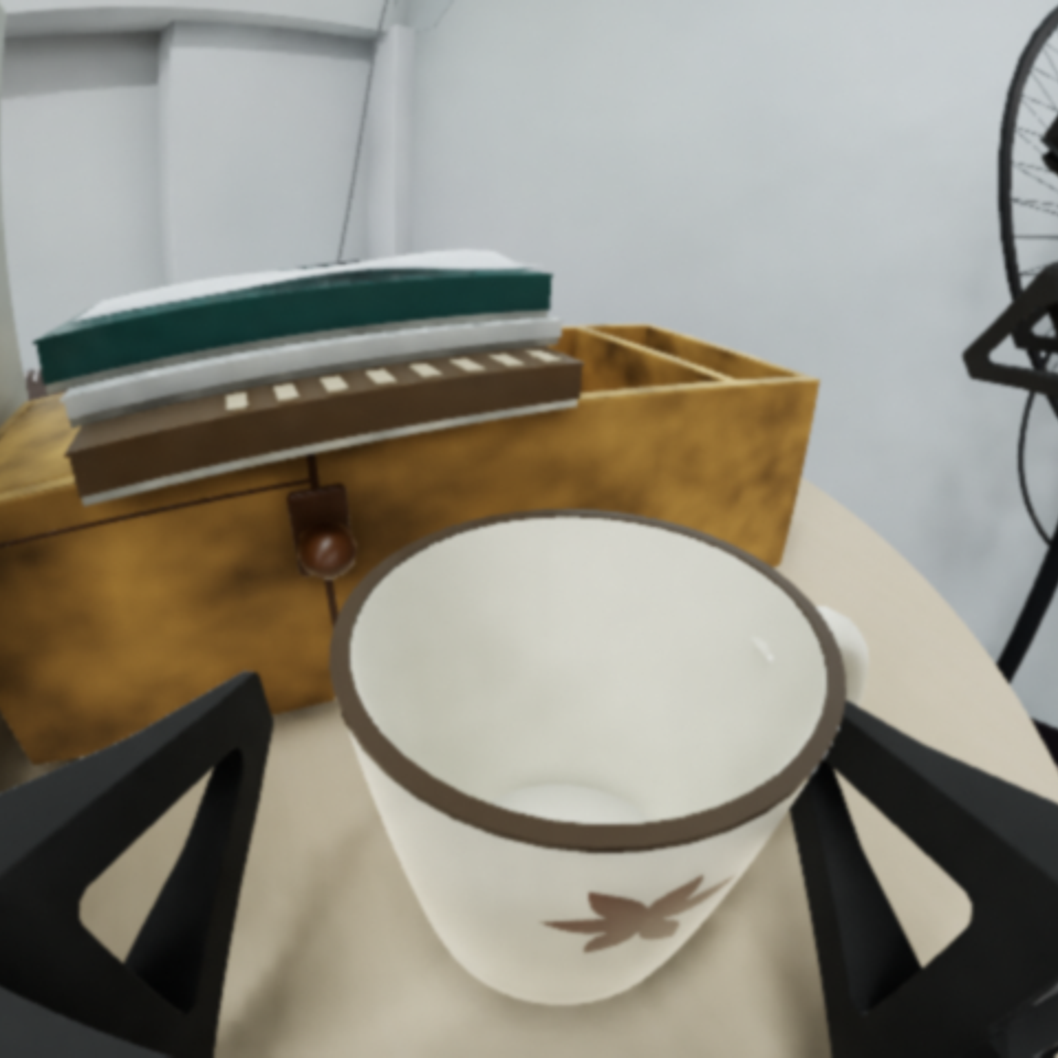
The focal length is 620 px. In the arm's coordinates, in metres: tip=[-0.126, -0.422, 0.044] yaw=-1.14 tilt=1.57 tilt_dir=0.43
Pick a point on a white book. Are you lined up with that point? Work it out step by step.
White book: pixel (150, 397)
Where the gripper would land if lowered straight down: (520, 858)
Offset right in the picture ≈ -0.090 m
Offset up in the picture ≈ 0.046 m
Picture right, in the arm's axes = (cos(yaw), sin(yaw)) = (cos(-1.14), sin(-1.14)) = (0.418, -0.909)
Picture up, in the arm's axes = (-sin(yaw), cos(yaw)) = (0.909, 0.418)
Move = offset right · picture right + offset up · picture up = -0.090 · (0.418, -0.909) + 0.046 · (0.909, 0.418) = (0.004, 0.101) m
New position = tip + move = (-0.126, -0.422) + (0.004, 0.101) = (-0.122, -0.321) m
Distance to move = √(0.004² + 0.101²) = 0.101 m
Lined up (within 0.02 m)? 0.101 ≥ 0.02, so no
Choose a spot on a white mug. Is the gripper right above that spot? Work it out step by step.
White mug: pixel (516, 688)
Where the gripper would land if lowered straight down: (520, 858)
Offset right in the picture ≈ -0.002 m
Offset up in the picture ≈ 0.025 m
Picture right, in the arm's axes = (cos(yaw), sin(yaw)) = (cos(-1.14), sin(-1.14)) = (0.418, -0.909)
Picture up, in the arm's axes = (-sin(yaw), cos(yaw)) = (0.909, 0.418)
Move = offset right · picture right + offset up · picture up = -0.002 · (0.418, -0.909) + 0.025 · (0.909, 0.418) = (0.022, 0.012) m
New position = tip + move = (-0.126, -0.422) + (0.022, 0.012) = (-0.104, -0.410) m
Distance to move = √(0.022² + 0.012²) = 0.025 m
Lined up (within 0.02 m)? 0.025 ≥ 0.02, so no
